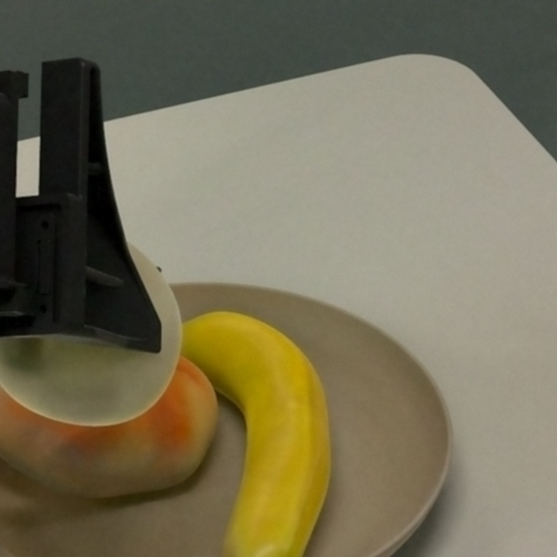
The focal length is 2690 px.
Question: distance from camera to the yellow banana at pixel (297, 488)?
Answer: 3.7 feet

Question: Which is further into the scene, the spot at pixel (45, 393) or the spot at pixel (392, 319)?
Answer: the spot at pixel (392, 319)

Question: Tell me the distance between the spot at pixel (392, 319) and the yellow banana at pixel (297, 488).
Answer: 0.6 feet

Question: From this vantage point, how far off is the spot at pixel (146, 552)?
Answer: 3.7 feet

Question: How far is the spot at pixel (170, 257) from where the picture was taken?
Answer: 4.4 feet

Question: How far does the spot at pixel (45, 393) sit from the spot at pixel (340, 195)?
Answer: 1.3 feet

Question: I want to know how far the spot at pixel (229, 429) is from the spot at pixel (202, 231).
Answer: 0.5 feet

